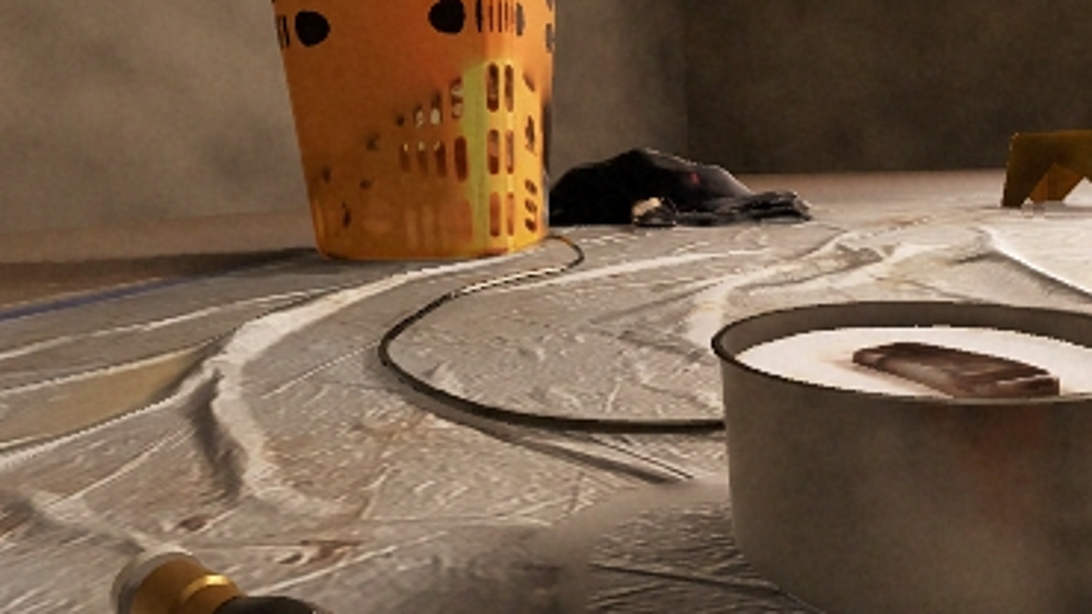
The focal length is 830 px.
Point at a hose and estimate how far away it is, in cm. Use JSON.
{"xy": [544, 420], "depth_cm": 38.5}
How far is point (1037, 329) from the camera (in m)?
0.282
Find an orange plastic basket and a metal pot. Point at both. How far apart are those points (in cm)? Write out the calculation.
Orange plastic basket: pixel (361, 19), depth ≈ 103.8 cm
Metal pot: pixel (883, 461), depth ≈ 19.9 cm
Difference across the image ≈ 51.7 cm
Depth difference = 103.8 − 19.9 = 83.9 cm
Distance = √(difference across the image² + depth difference²) = √(51.7² + 83.9²) = 98.5 cm
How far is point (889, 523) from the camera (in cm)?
20.2
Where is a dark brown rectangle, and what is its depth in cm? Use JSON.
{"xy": [928, 370], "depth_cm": 22.6}
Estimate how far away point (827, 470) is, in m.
0.209
